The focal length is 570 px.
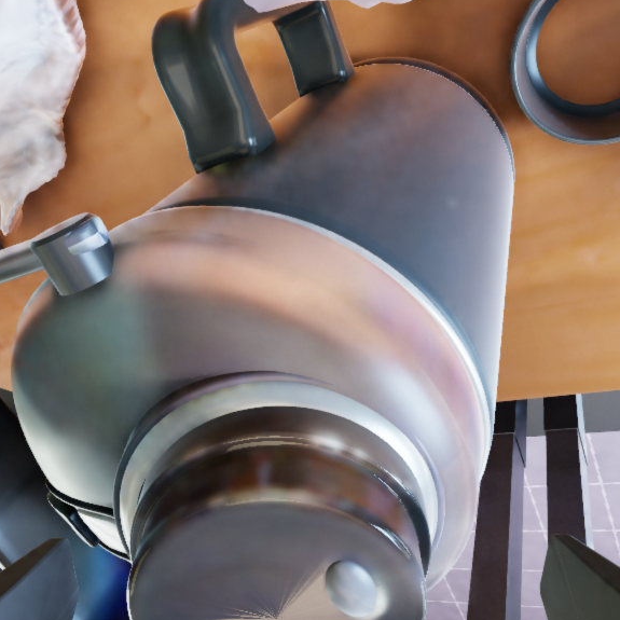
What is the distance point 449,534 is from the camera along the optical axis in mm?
131

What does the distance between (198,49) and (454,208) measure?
0.089 m

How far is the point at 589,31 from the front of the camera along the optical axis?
0.859 feet

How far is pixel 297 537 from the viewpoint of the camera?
0.096 meters

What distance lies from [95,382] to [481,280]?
10.9 cm

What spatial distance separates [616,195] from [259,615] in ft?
0.919

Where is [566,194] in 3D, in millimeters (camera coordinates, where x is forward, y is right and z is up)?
(303, 136, 61)

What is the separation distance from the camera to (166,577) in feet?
0.326

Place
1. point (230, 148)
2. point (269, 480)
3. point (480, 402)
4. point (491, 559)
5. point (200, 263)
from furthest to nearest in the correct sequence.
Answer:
1. point (491, 559)
2. point (230, 148)
3. point (480, 402)
4. point (200, 263)
5. point (269, 480)

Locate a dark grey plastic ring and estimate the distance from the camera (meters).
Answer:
(547,106), 0.276 meters

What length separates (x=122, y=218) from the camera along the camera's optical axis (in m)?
0.406

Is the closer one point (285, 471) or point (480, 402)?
point (285, 471)

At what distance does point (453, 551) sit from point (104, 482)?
0.086 metres

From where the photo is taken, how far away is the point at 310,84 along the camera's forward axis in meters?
0.256

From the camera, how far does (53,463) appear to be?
0.150 m

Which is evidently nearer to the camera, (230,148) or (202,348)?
(202,348)

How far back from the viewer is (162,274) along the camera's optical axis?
0.117 m

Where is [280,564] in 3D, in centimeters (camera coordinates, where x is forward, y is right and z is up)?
(9.8, -0.5, -4.4)
